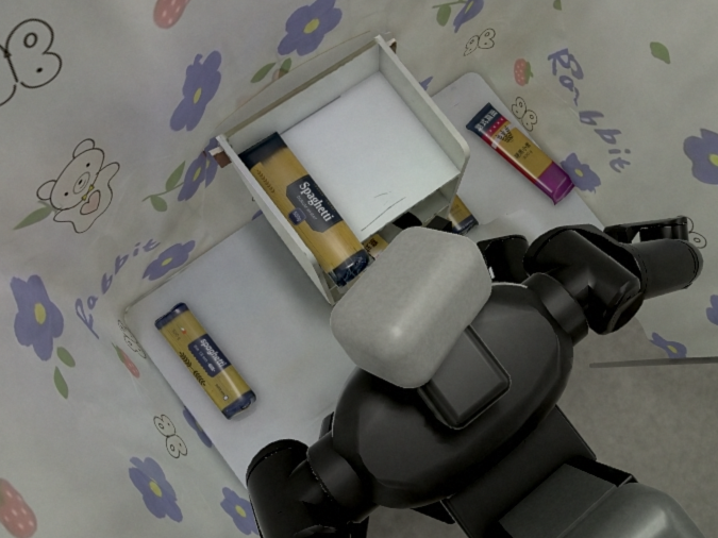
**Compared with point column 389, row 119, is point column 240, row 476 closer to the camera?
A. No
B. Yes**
A

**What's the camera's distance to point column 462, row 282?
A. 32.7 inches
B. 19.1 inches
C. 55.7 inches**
B

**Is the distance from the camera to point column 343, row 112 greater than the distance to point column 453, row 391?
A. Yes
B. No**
A

